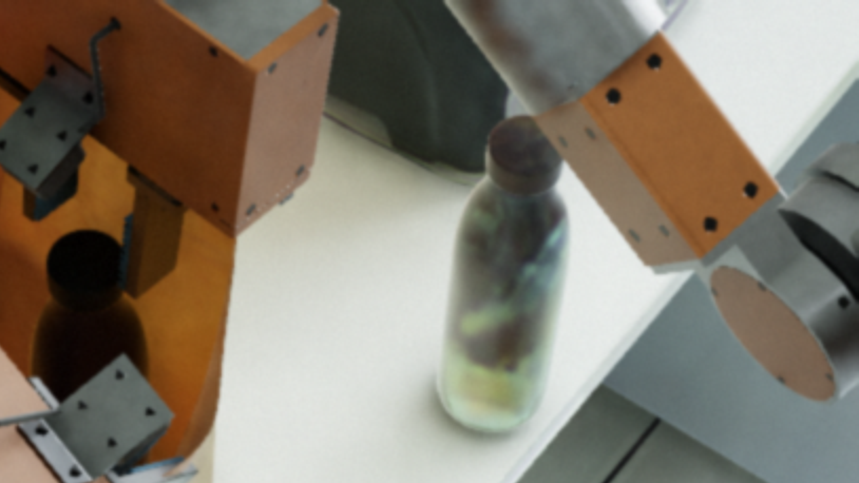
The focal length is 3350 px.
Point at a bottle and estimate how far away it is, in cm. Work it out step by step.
Position in the image: (503, 336)
Edges: (445, 298), (561, 313)
Span in the image = √((561 - 445)² + (313 - 298)²) = 117 px
True span ≈ 4.9 cm
Depth = focal length × true span / span in the image = 3350 × 4.9 / 117 = 140.3 cm
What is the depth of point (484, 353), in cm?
143.8
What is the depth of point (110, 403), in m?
1.102
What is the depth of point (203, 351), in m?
1.357
